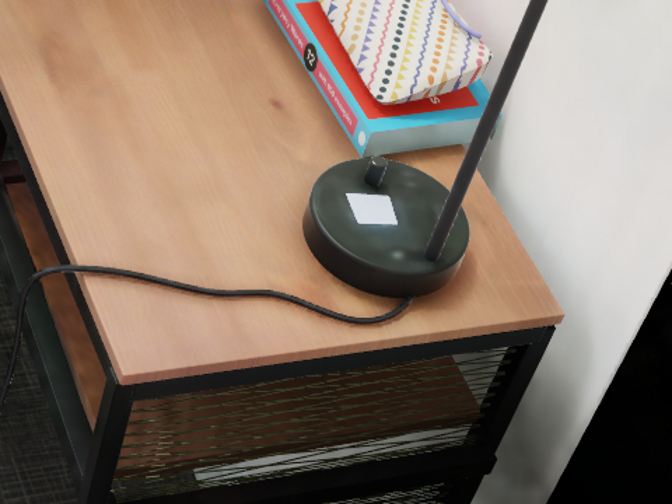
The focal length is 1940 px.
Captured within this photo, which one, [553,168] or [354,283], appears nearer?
[354,283]

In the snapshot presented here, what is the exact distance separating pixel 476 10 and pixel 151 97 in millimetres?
281

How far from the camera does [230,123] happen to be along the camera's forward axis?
4.980 feet

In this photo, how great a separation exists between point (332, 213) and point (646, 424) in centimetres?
114.8

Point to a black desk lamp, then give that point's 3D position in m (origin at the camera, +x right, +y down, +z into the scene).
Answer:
(371, 228), at (0.026, -0.017, 1.429)

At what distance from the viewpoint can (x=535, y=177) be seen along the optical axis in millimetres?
1536

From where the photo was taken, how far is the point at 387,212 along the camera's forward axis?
144.7 centimetres

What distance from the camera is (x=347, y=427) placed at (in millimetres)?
1480

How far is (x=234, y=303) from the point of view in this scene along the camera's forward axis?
138.1 cm

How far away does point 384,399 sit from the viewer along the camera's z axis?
147.1 centimetres

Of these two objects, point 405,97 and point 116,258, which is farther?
point 405,97

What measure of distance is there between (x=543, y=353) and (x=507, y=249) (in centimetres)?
8.4

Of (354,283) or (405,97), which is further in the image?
(405,97)

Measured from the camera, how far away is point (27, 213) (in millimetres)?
1577

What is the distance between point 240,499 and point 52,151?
0.966ft

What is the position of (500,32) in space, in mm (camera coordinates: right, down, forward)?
(132, -176, 1564)

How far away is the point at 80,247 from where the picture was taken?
1382 mm

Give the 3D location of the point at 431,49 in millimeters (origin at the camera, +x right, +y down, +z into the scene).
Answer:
(76, -160, 1538)
